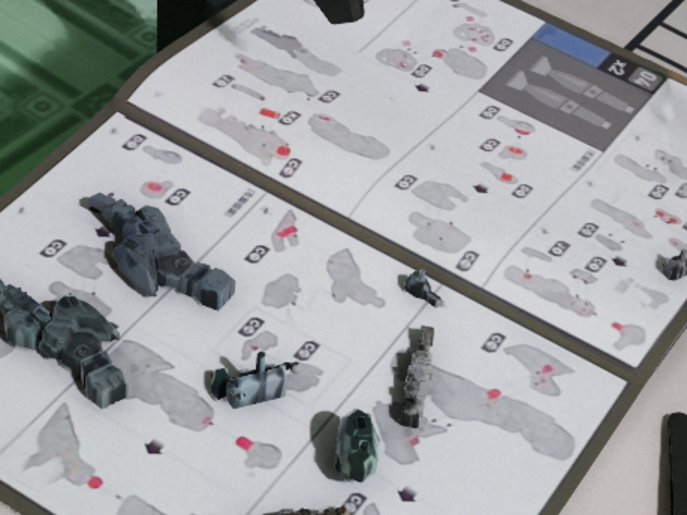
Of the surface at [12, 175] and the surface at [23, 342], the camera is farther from the surface at [12, 175].
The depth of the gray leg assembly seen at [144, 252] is 637 millimeters.
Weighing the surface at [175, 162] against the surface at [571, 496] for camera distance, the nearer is the surface at [571, 496].
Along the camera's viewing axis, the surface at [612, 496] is 599 millimeters out.
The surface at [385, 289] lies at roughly 652 millimeters from the camera.
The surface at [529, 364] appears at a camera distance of 633 millimeters.
